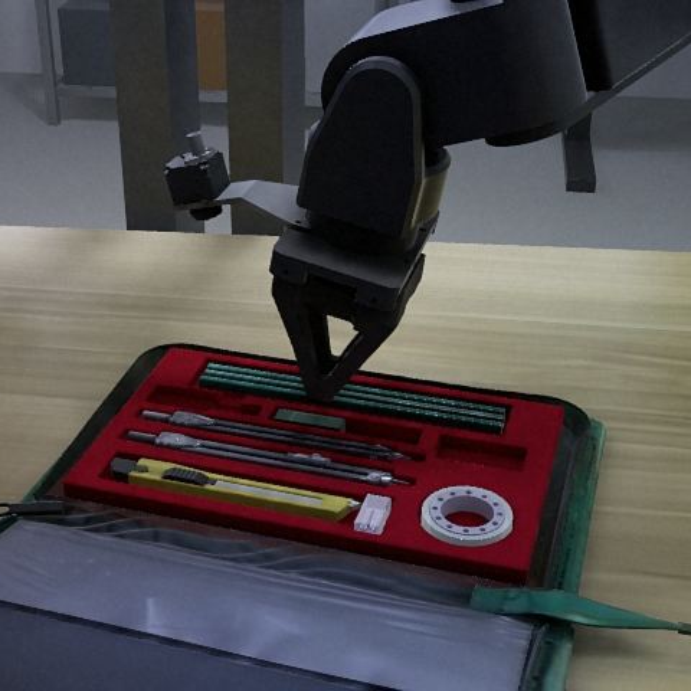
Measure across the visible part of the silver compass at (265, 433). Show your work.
Actual span ≈ 15.4 cm
Edge pixels: (142, 412), (411, 458)
Span in pixels = √((411 - 142)² + (458 - 412)²) = 273 px
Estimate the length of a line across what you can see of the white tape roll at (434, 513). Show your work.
Actual span ≈ 4.4 cm
Edge pixels: (422, 516), (512, 516)
Span in pixels = 512 - 422 = 90 px
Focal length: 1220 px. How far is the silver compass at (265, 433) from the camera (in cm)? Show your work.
Distance from the camera = focal length × actual span / span in pixels = 1220 × 15.4 / 273 = 68.8 cm
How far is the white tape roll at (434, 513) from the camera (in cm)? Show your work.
Distance from the camera = focal length × actual span / span in pixels = 1220 × 4.4 / 90 = 59.6 cm
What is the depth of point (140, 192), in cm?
102.8
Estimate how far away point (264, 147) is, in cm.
98.1
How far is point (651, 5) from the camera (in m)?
0.580
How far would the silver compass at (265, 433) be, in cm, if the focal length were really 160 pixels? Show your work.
Distance from the camera = focal length × actual span / span in pixels = 160 × 15.4 / 273 = 9.0 cm
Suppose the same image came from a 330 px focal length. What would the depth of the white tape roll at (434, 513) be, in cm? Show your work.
Distance from the camera = focal length × actual span / span in pixels = 330 × 4.4 / 90 = 16.1 cm
